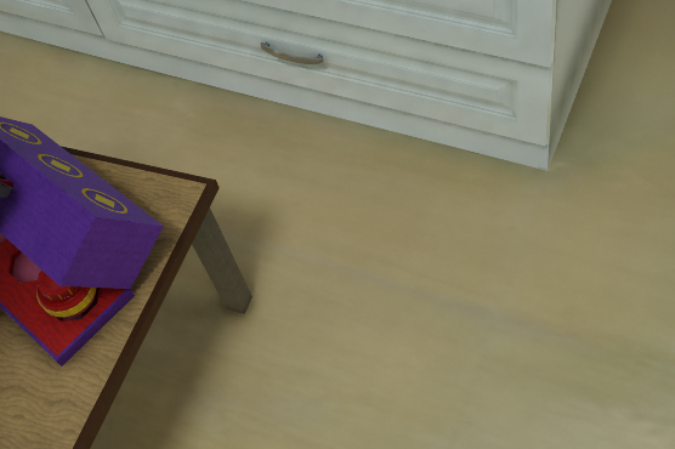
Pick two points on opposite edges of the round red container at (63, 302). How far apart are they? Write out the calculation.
Physical size ≈ 5.7 cm
Edges: (39, 302), (92, 302)
Apparent size = 92 − 39 = 53 px
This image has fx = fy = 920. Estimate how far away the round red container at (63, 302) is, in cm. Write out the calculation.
Distance from the camera = focal length × physical size / apparent size = 920 × 5.7 / 53 = 98.9 cm
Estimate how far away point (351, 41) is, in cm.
134.0
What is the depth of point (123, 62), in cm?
169.6
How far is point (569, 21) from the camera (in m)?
1.25
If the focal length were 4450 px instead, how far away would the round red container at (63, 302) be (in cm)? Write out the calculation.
Distance from the camera = focal length × physical size / apparent size = 4450 × 5.7 / 53 = 478.6 cm
